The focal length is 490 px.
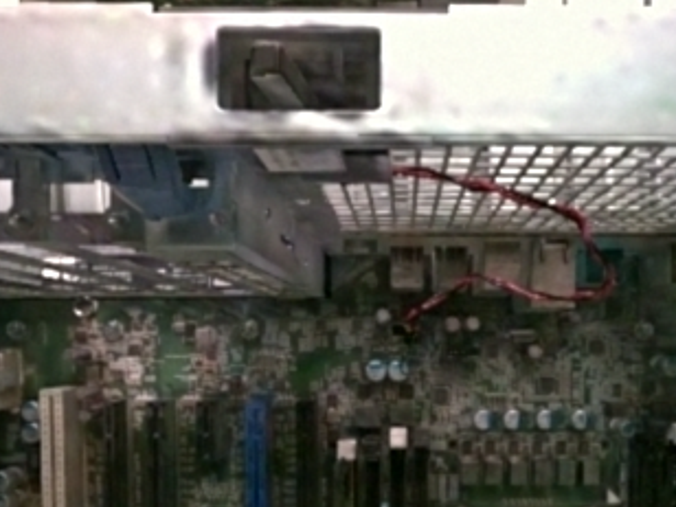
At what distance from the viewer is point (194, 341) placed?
217 mm

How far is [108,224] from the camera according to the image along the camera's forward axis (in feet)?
0.375

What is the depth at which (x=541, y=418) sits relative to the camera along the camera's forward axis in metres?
0.181

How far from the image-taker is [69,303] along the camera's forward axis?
0.225 meters

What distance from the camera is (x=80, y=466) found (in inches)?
8.28

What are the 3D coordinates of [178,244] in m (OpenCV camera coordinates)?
(-0.031, 0.001, 0.111)

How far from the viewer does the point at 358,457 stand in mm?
196

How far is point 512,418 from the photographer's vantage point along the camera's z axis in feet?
0.598

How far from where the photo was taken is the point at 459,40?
65mm

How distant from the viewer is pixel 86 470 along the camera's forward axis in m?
0.212

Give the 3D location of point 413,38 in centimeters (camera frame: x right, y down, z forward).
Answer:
(1.1, -2.4, 6.6)

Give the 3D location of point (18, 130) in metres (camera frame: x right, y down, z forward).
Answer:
(-0.037, -0.012, 0.071)
